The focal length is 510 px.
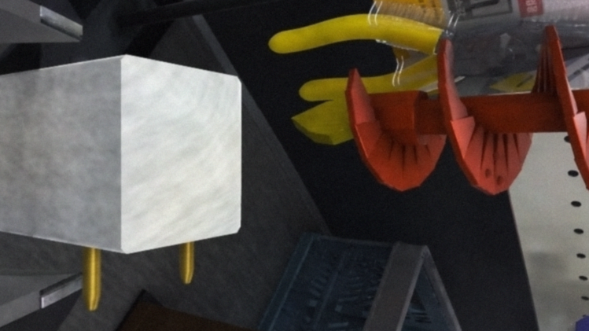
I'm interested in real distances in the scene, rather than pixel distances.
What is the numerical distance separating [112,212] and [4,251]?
0.843 feet

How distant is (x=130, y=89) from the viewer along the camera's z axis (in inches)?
4.56

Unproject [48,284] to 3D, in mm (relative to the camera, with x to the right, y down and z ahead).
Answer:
(-66, 32, 137)

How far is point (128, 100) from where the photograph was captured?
4.55 inches

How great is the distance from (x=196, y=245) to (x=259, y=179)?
110 millimetres

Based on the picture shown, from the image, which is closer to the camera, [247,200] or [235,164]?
[235,164]

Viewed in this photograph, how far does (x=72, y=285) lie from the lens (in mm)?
146

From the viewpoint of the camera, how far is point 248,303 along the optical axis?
53.1 centimetres

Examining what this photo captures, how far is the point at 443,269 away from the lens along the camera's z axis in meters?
0.615

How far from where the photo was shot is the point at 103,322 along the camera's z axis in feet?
1.270

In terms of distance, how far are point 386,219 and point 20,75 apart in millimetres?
494

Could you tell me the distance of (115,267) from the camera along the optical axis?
1.295 ft

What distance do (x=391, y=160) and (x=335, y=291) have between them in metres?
0.353

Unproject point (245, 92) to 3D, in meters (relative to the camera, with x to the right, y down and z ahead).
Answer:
(-0.050, -0.075, 0.517)

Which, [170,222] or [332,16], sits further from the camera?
[332,16]

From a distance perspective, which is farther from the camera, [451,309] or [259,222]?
[451,309]

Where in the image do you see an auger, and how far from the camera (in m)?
(481, 146), 0.195 m

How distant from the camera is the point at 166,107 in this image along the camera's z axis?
118 millimetres
